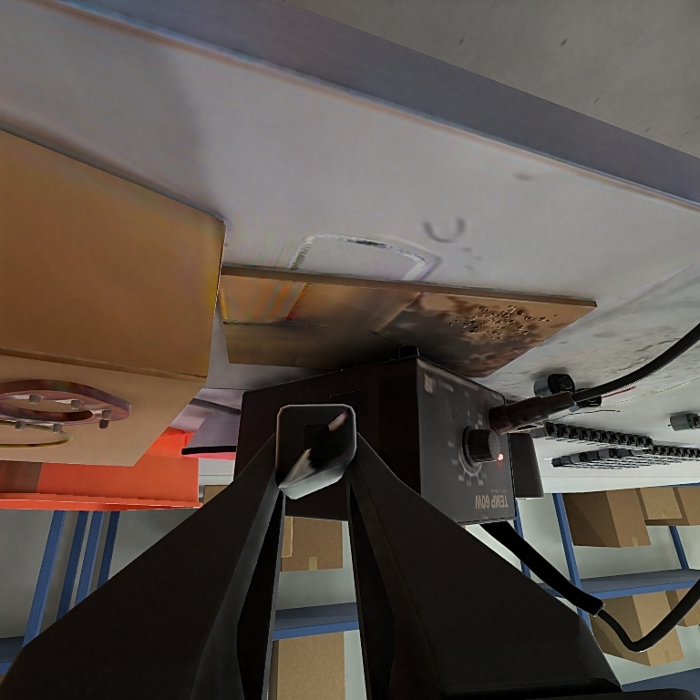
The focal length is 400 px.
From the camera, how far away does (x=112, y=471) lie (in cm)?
31.1

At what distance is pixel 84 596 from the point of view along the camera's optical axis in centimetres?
151.5

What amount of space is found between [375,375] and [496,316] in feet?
0.215

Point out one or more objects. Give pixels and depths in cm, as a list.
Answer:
- black block (321, 452): 8.8 cm
- black soldering iron (495, 530): 31.0 cm
- red ring (104, 410): 11.6 cm
- black cable (657, 635): 22.7 cm

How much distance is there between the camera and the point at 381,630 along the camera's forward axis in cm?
8.7

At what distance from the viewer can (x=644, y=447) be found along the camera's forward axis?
50.8 centimetres

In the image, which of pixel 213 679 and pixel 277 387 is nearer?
pixel 213 679

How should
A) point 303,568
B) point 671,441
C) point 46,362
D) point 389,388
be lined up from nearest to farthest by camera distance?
point 46,362, point 389,388, point 671,441, point 303,568

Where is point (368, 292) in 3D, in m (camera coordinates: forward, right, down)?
(0.163, 0.008, -0.023)

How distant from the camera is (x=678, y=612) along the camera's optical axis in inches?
8.70

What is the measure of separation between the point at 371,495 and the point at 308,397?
0.537 ft

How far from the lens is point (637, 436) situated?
0.503 metres

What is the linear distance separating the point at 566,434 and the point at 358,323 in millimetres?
338

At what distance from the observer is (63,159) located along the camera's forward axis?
4.00 inches

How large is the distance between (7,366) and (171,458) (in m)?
0.307

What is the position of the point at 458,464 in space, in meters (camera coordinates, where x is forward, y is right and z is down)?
(0.208, 0.056, 0.059)

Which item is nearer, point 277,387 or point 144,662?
point 144,662

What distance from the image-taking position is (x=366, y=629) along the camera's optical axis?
87mm
